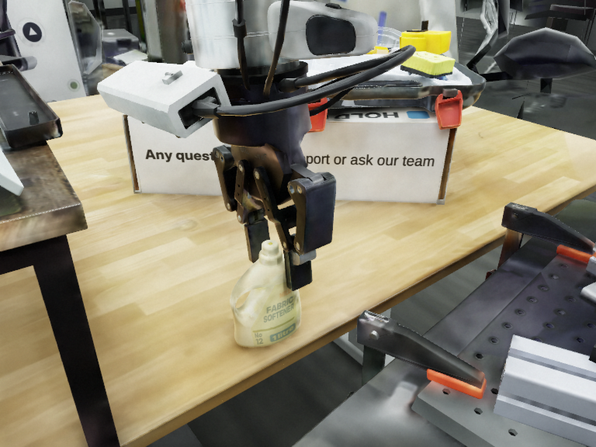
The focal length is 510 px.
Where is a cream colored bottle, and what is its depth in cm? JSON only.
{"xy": [278, 317], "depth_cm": 43.4}
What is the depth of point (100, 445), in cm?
34.5
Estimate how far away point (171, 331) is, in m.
0.462
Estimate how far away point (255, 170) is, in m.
0.384
